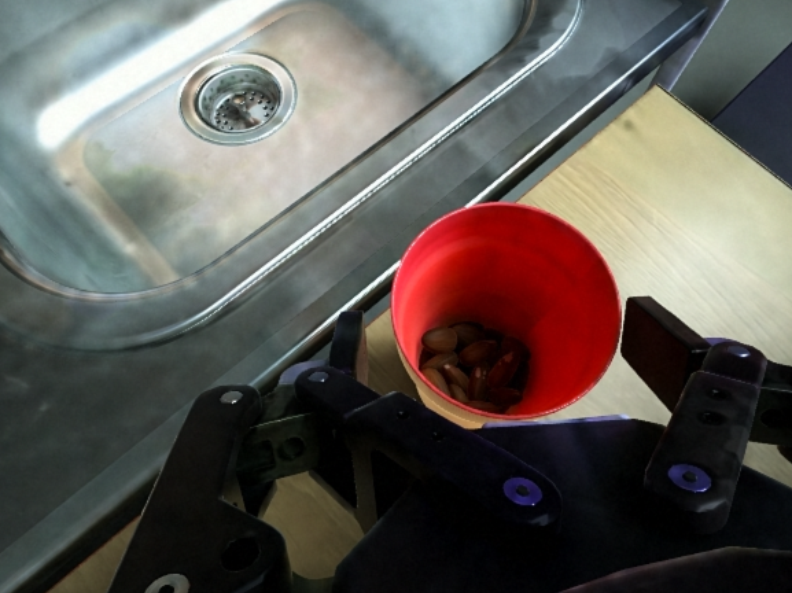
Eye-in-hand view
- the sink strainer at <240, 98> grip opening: 0.082 metres
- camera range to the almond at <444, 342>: 0.237 metres
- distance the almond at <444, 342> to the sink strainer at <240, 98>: 0.409 metres
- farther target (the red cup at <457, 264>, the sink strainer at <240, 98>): the sink strainer
